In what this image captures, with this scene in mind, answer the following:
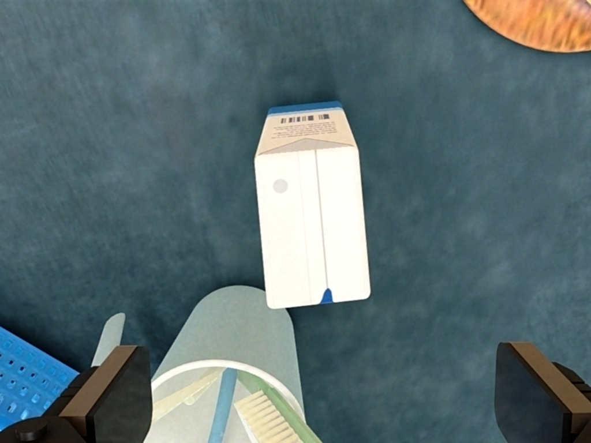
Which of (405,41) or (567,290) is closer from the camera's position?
(405,41)

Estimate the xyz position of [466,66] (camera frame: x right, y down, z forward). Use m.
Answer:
(0.090, -0.082, 0.308)

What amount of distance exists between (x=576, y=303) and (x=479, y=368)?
72 millimetres

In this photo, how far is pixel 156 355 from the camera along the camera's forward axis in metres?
0.374

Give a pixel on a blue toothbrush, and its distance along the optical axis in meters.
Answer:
(221, 423), 0.297 meters

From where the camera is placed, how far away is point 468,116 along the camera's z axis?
317 millimetres

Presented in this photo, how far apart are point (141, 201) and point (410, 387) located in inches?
8.16

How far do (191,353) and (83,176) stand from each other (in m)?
0.130

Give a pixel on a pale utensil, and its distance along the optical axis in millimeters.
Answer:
(174, 401), 237 millimeters

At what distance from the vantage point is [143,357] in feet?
0.460

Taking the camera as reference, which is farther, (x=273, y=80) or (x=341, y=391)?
(x=341, y=391)

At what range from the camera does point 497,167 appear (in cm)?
32.7

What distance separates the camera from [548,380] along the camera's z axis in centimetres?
11.8

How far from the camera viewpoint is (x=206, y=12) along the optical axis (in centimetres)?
30.0

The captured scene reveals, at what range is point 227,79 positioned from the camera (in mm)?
312

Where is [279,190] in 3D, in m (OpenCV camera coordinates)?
(-0.006, -0.012, 0.223)

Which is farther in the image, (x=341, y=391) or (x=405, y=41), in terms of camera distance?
(x=341, y=391)

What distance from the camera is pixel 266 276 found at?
23.7 cm

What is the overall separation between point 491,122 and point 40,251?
270 millimetres
